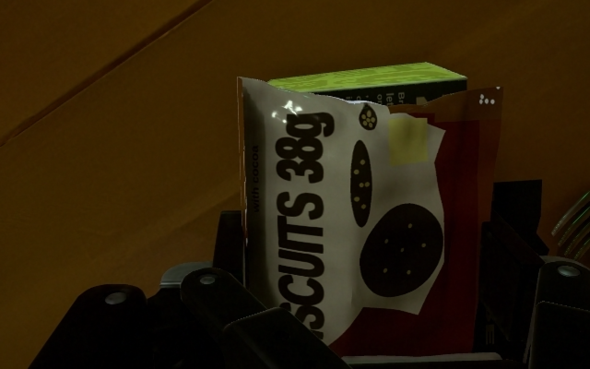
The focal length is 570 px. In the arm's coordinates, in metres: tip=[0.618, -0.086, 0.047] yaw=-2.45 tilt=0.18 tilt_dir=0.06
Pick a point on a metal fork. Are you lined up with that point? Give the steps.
Metal fork: pixel (566, 218)
Spot straight below the gripper: (352, 225)
Offset right in the image ≈ 0.094 m
Offset up in the image ≈ -0.017 m
Image right, in the arm's axes = (cos(yaw), sin(yaw)) = (cos(-2.45), sin(-2.45)) = (-0.770, -0.638)
Image up, in the arm's axes = (-sin(yaw), cos(yaw)) = (0.638, -0.770)
Move = offset right × image right + offset up × image up = 0.094 × (-0.770, -0.638) + (-0.017) × (0.638, -0.770) = (-0.083, -0.047) m
Target = tip + move = (0.618, -0.086) + (-0.083, -0.047) = (0.535, -0.133) m
Distance to move = √((-0.083)² + (-0.047)²) = 0.095 m
Lined up (within 0.02 m)? 0.095 ≥ 0.02, so no
